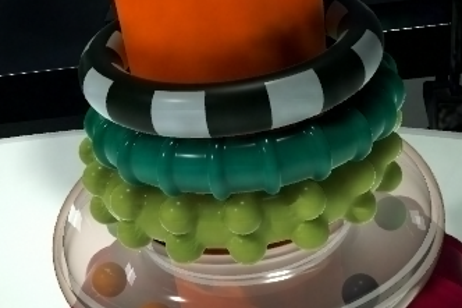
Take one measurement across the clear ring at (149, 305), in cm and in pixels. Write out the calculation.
Actual size ≈ 7.4 cm
Edges: (60, 288), (443, 241)
Apparent size = √((443 − 60)² + (288 − 241)²) = 386 px
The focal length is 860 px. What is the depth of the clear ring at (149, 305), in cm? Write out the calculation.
Depth = focal length × actual size ÷ apparent size = 860 × 7.4 ÷ 386 = 16.5 cm
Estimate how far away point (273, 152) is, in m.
0.145
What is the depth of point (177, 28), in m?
0.147
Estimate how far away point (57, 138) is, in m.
0.442
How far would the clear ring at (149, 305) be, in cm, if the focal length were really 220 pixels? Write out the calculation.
Depth = focal length × actual size ÷ apparent size = 220 × 7.4 ÷ 386 = 4.2 cm
